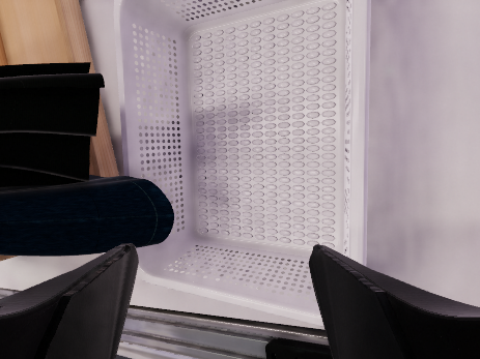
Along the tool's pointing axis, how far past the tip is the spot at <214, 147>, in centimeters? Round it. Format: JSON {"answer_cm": 26}
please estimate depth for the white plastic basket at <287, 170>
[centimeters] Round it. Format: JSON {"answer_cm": 39}
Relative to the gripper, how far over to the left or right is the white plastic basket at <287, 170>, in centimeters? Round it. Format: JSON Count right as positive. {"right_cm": 7}
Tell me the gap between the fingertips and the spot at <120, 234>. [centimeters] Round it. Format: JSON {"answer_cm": 22}
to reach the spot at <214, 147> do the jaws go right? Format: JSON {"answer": false}
